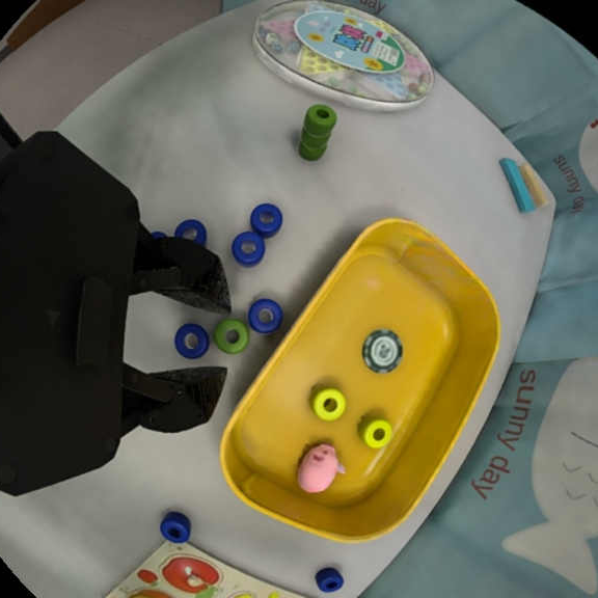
From the hand's current position, the yellow box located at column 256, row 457 is to the right.
Along the tool axis, the fruit peg puzzle board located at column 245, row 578 sits beyond the tool tip by one inch.
Along the gripper's pointing direction, the green white poker chip lies ahead of the fingertips by three inches.
The lateral correction needed for the green white poker chip is to the right.
Aiming the tool tip at the yellow-green bead located at column 330, row 413 without moving forward requires three inches right and two inches down.
Looking down the gripper's axis, the fingertips are behind the blue bead located at column 327, row 578 by two inches.
To bring the tool in line with the point at column 282, row 397, nudge it right.
The gripper is lined up with the fruit peg puzzle board once it moves zero inches left and nine inches down.
